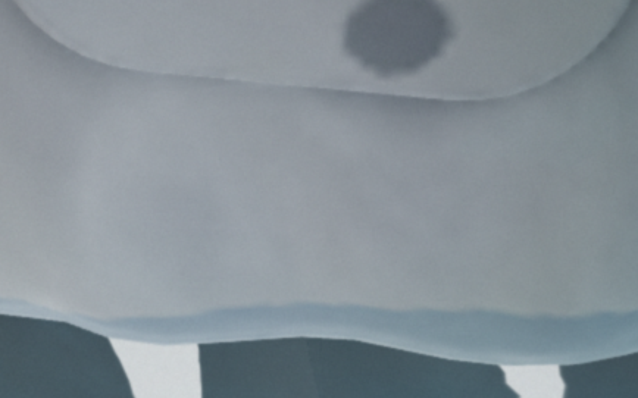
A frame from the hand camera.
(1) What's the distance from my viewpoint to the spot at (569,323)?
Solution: 16.2 centimeters
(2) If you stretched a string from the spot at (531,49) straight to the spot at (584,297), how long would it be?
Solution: 3.9 centimeters
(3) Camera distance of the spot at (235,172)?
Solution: 14.5 centimeters
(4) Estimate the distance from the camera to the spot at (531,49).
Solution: 13.2 centimeters
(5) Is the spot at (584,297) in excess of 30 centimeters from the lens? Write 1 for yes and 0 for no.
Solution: 0
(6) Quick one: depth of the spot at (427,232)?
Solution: 15.1 centimeters
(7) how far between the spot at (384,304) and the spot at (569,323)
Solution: 2.3 centimeters
